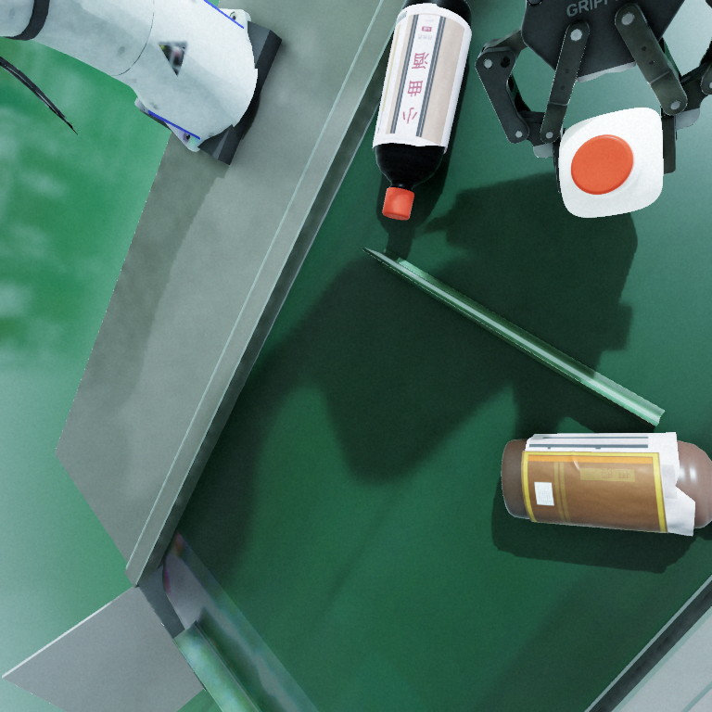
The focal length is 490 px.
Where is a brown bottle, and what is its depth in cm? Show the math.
Location: (587, 485)
Edge pixels: (606, 433), (606, 528)
Apparent size = 528 − 433 = 95 px
Physical size ≈ 7.4 cm
Depth = focal length × physical size ÷ apparent size = 490 × 7.4 ÷ 95 = 38.2 cm
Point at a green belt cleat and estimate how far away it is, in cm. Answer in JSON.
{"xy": [636, 407], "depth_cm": 41.0}
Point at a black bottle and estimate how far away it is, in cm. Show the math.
Location: (417, 100)
Edge pixels: (384, 85), (457, 100)
Apparent size = √((457 − 384)² + (100 − 85)²) = 75 px
Physical size ≈ 7.4 cm
Depth = focal length × physical size ÷ apparent size = 490 × 7.4 ÷ 75 = 48.3 cm
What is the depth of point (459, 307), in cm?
47.2
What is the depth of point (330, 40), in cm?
58.9
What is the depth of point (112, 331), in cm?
82.2
